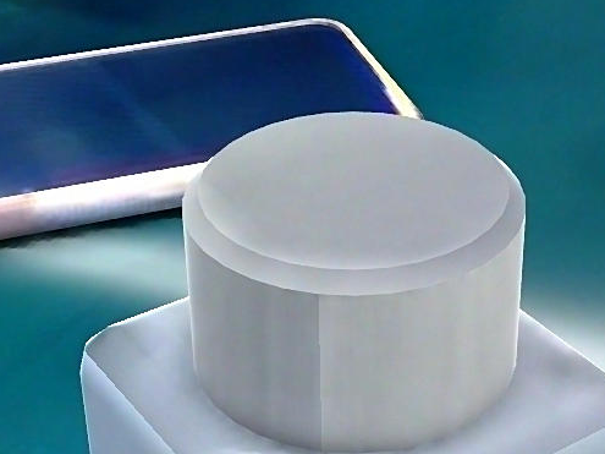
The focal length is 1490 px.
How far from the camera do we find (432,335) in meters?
0.17

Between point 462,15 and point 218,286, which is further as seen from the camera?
point 462,15

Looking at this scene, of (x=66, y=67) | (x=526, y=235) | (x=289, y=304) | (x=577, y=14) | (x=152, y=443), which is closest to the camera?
(x=289, y=304)

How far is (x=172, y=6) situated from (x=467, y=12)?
9.5cm

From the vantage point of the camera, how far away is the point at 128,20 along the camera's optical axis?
1.564 ft

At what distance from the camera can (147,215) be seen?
0.38 metres

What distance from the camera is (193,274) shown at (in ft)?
0.57

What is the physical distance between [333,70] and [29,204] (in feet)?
0.33

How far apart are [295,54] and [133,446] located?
0.25 metres

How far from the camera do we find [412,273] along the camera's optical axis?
6.34 inches

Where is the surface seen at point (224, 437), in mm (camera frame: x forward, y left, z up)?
(175, 9, -25)

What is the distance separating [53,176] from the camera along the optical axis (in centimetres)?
37.0

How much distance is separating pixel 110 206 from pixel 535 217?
0.344 feet

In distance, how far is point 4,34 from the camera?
46.9 cm

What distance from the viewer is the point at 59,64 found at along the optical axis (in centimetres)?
42.4

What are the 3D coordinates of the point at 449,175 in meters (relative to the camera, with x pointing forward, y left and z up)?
(0.177, -0.017, 0.006)

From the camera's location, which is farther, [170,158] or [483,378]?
[170,158]
